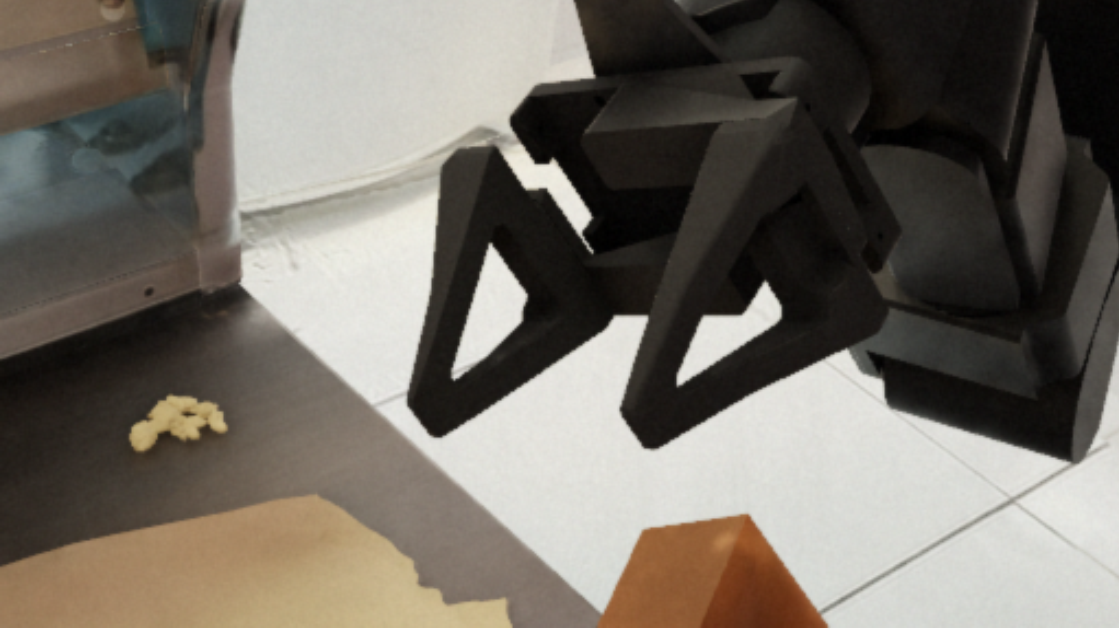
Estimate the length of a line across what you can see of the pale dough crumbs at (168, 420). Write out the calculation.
Real span: about 3.5 cm
Endpoints: (131, 428), (216, 410)
Span in pixels = sqrt((216 - 131)^2 + (428 - 410)^2) = 87 px
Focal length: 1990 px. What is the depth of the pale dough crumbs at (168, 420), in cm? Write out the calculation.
Depth = focal length * real span / span in pixels = 1990 * 3.5 / 87 = 80.1 cm
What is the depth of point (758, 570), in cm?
27.3
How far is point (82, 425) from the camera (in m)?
0.81
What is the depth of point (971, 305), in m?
0.74
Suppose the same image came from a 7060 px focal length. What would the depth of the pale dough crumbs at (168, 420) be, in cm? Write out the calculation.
Depth = focal length * real span / span in pixels = 7060 * 3.5 / 87 = 284.0 cm
